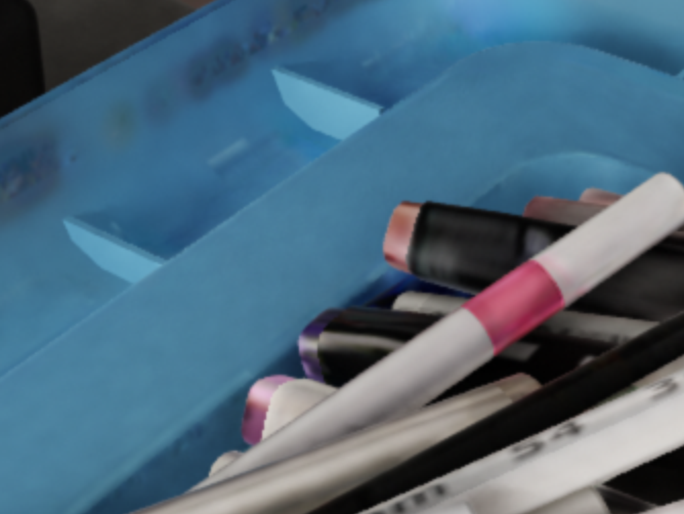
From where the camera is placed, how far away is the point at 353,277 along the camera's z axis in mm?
329

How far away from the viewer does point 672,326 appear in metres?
0.266

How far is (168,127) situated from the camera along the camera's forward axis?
0.368 m

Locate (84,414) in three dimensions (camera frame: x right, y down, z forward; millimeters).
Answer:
(-40, 24, 301)

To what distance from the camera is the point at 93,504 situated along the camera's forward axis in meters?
0.285

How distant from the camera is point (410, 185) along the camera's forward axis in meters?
0.352

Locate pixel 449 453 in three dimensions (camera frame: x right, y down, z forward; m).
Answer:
(0.015, 0.027, 0.259)

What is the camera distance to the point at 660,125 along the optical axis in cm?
36.9

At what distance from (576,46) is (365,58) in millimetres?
45

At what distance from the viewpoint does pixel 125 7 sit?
899 millimetres

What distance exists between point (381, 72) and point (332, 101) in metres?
0.027

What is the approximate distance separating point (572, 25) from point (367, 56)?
47mm

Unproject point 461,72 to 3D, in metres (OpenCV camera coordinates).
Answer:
(0.024, -0.037, 0.386)

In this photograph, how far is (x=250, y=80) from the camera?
38.3 cm

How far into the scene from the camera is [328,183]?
13.89 inches
